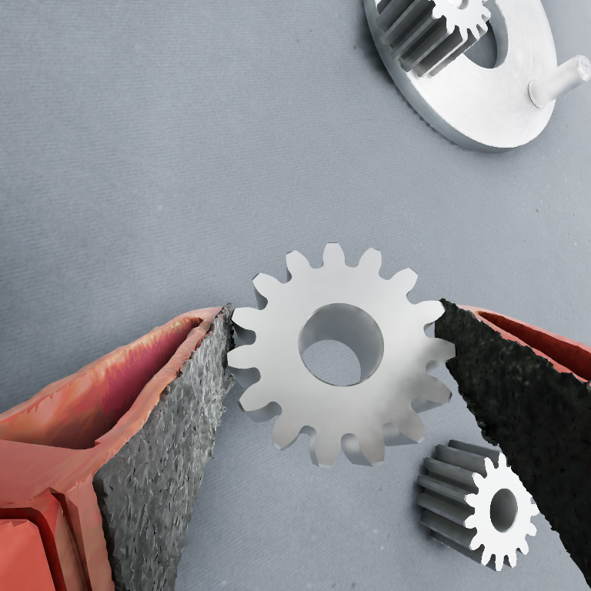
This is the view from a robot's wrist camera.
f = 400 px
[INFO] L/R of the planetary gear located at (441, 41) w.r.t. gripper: right
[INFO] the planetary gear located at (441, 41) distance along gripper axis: 10.8 centimetres
